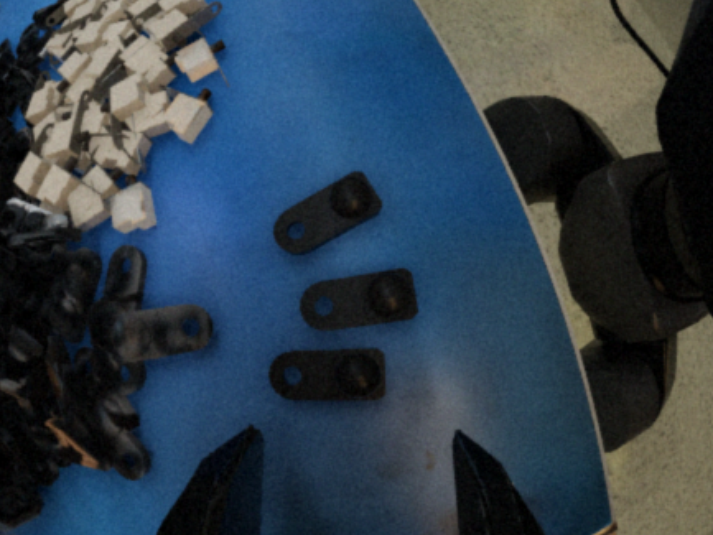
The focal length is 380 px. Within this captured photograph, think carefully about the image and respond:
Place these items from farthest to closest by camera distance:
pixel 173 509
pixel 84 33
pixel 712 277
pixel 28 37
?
pixel 28 37
pixel 84 33
pixel 712 277
pixel 173 509

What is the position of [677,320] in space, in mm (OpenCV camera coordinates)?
(216, 36, 189)

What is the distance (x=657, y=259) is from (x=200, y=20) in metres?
0.29

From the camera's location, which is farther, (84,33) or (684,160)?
(84,33)

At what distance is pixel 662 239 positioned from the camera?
0.17 m

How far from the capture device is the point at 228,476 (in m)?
0.08

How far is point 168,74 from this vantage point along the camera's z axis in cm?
15.8

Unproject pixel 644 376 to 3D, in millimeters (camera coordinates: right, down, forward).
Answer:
(225, 86, 229)

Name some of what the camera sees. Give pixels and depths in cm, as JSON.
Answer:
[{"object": "black bracket", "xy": [343, 366], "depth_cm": 13.1}, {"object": "white block", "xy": [135, 204], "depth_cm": 14.3}]

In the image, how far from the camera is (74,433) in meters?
0.12

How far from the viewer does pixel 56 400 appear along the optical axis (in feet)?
0.44

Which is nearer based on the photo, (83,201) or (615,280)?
(83,201)

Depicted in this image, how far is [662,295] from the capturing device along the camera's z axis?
19.2 centimetres

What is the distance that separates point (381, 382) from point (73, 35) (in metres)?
0.27

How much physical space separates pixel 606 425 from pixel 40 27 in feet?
1.75

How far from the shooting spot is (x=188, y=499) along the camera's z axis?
70 millimetres

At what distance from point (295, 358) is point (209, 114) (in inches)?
4.61

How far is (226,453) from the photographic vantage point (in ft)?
0.29
